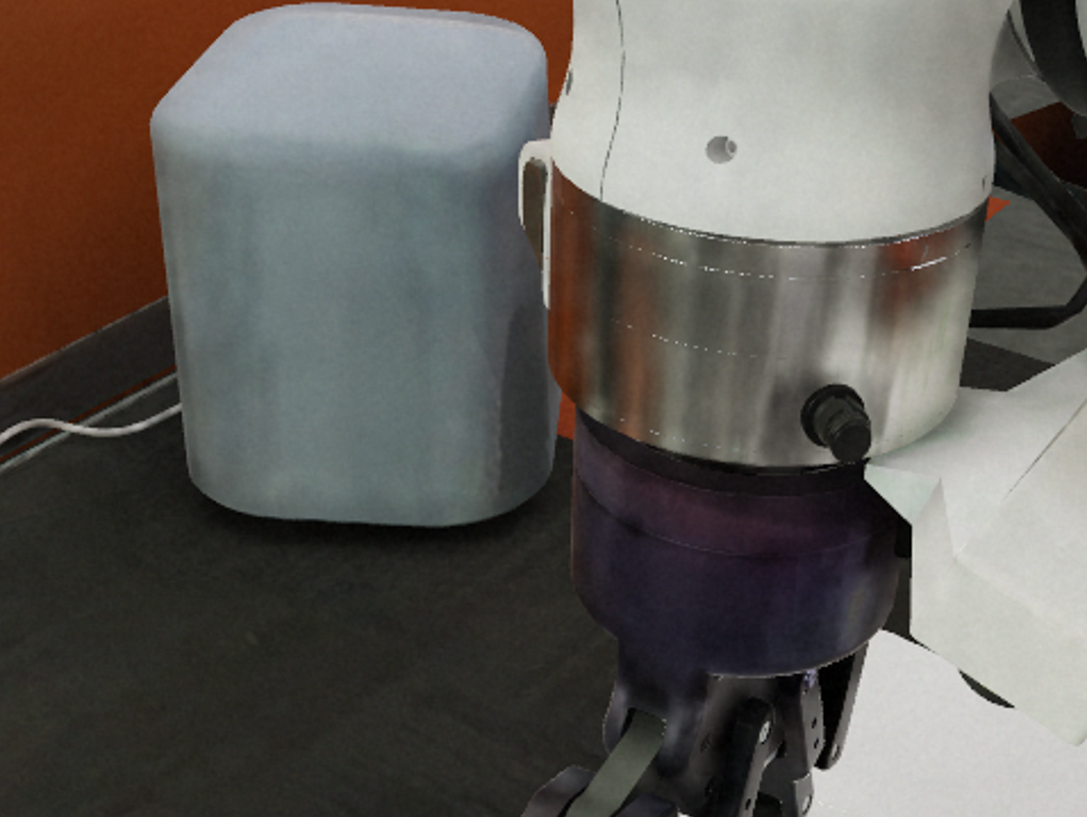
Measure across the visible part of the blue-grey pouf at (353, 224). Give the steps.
Physical span ≈ 56.9 cm
Endpoints: (345, 4), (366, 523)
Span in the image = √((366 - 345)² + (523 - 4)²) = 519 px
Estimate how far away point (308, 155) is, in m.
1.722
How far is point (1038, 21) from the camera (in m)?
0.356
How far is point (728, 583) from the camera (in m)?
0.375
